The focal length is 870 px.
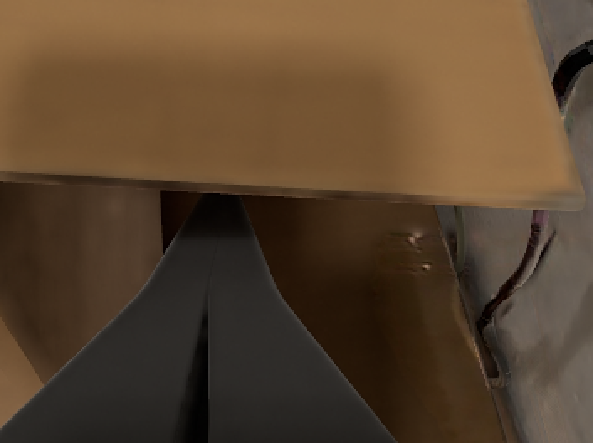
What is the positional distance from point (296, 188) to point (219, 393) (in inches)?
1.10

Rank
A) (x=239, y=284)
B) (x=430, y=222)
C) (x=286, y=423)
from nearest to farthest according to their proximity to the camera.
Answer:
(x=286, y=423), (x=239, y=284), (x=430, y=222)

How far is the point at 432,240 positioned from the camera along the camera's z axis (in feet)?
1.465

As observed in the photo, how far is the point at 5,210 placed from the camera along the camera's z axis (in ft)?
0.362

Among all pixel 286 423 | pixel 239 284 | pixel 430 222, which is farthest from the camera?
pixel 430 222

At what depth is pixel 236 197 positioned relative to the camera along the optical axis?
12.2 cm

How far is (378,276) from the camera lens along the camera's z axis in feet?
1.430

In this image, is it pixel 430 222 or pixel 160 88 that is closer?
pixel 160 88

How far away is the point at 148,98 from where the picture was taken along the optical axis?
0.097 meters

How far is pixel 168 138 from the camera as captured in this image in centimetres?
9.5

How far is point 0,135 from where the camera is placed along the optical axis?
8.9 cm

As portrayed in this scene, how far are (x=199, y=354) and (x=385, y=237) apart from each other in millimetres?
362

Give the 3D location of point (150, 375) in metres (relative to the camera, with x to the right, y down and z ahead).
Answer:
(-0.013, 0.014, 0.081)

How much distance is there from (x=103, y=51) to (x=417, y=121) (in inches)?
1.53

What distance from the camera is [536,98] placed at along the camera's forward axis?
115 millimetres

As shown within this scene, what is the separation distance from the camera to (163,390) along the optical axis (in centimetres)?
7.9

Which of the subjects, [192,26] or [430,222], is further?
[430,222]

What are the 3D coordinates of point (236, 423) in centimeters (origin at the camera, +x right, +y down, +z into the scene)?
(-0.5, 1.7, 7.5)

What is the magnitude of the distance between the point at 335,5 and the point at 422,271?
335 mm

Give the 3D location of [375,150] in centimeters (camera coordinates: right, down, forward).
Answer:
(0.9, -0.8, 10.3)
